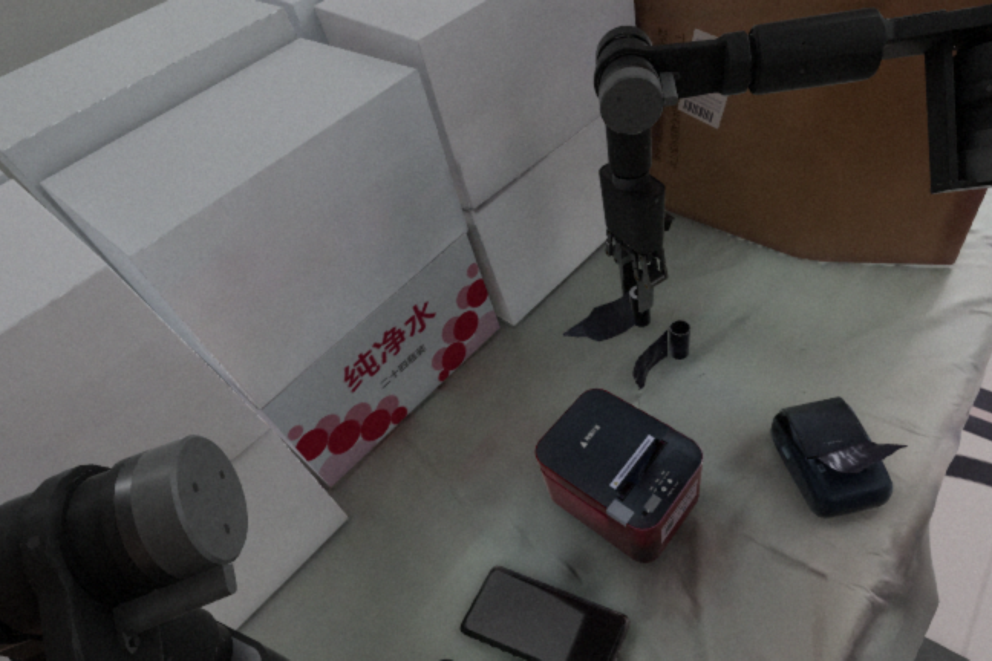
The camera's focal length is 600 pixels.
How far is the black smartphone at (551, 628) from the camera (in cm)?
63.9
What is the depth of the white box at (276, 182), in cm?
66.0
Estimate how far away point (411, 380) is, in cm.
83.7
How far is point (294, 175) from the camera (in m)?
0.584
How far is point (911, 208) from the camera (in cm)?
82.6
